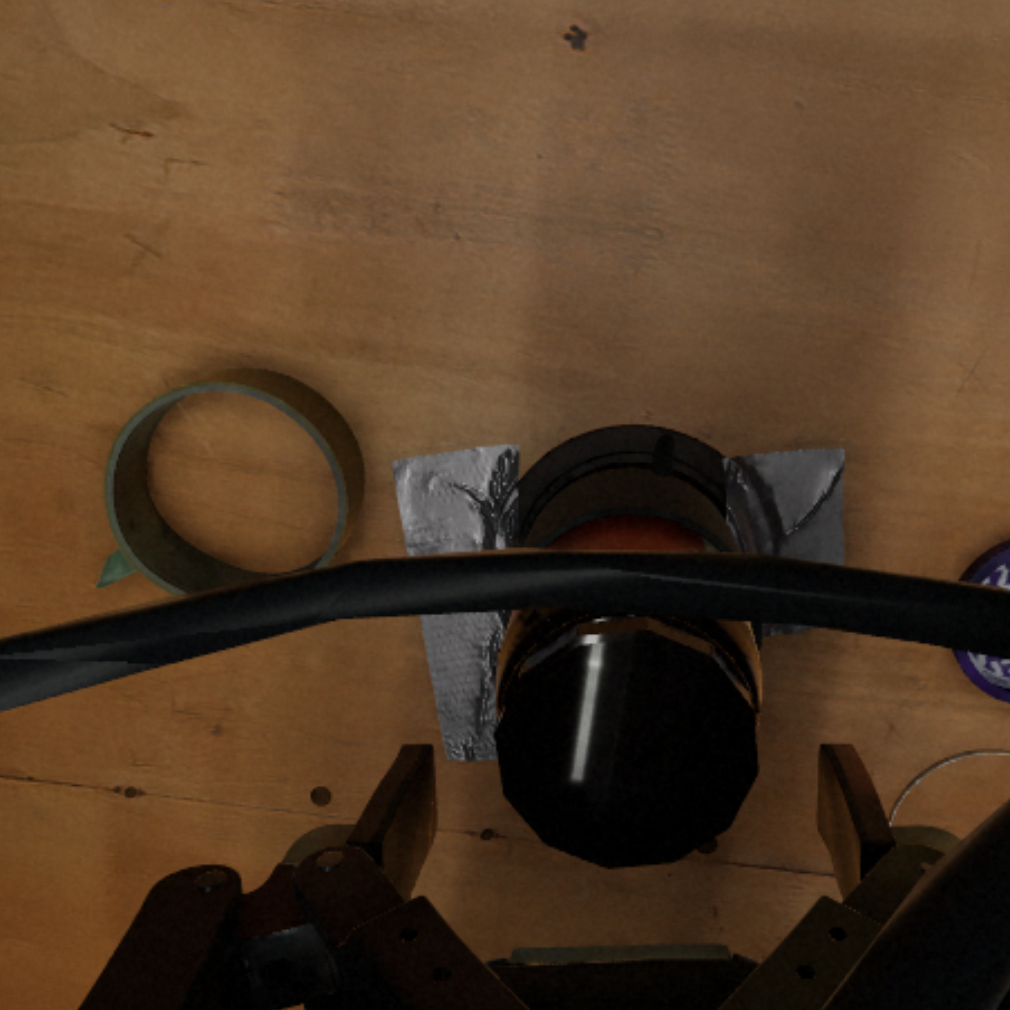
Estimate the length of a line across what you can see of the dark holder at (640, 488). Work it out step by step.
True size ≈ 7.7 cm
Edge pixels: (516, 486), (726, 488)
Size in the image = √((726 − 516)² + (488 − 486)²) = 210 px
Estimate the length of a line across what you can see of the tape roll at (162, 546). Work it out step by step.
True size ≈ 8.5 cm
Edge pixels: (105, 475), (363, 491)
Size in the image = √((363 − 105)² + (491 − 475)²) = 258 px
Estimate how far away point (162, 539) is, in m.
0.314
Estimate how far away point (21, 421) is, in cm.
31.5
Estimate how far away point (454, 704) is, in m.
0.339
